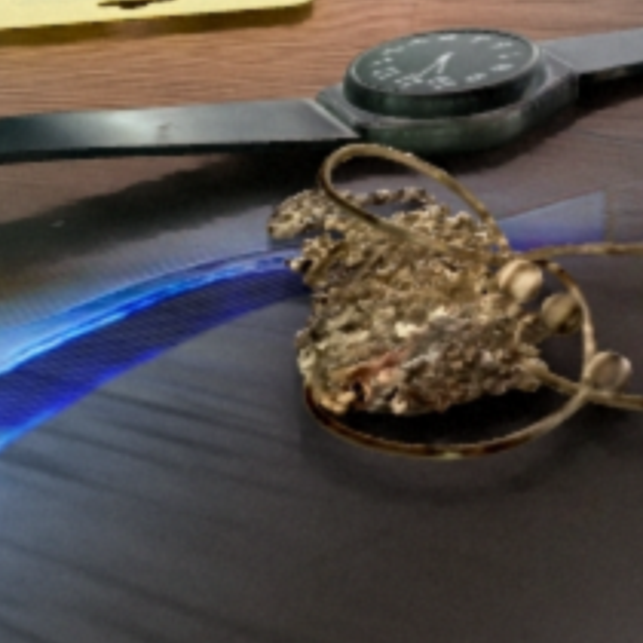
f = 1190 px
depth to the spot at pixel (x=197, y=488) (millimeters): 126
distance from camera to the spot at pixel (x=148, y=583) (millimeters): 114
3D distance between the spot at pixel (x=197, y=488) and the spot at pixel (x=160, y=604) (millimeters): 18
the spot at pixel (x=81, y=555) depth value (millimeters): 118
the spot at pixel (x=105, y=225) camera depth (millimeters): 186
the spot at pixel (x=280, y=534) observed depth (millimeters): 119
